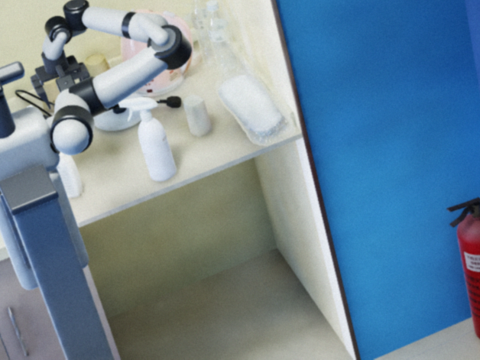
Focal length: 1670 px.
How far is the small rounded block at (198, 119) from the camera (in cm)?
435.0
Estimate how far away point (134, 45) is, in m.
4.511
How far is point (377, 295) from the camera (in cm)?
462.8
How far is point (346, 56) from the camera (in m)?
4.205
